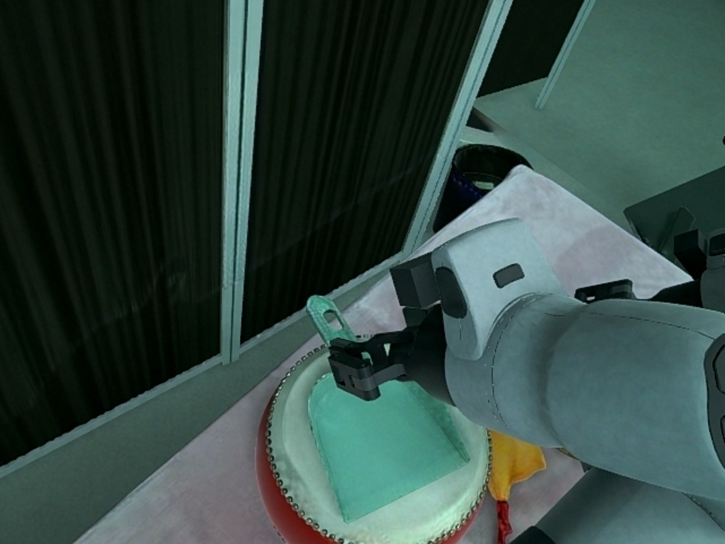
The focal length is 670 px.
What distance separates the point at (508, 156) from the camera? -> 1818mm.
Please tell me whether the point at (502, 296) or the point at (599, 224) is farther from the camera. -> The point at (599, 224).
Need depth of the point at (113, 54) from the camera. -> 794mm.
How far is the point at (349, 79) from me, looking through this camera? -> 1116mm.
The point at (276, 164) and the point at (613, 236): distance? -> 560mm.
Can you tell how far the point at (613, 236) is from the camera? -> 1012mm.
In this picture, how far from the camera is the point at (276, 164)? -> 1148mm.
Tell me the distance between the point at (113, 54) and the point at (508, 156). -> 1238mm.
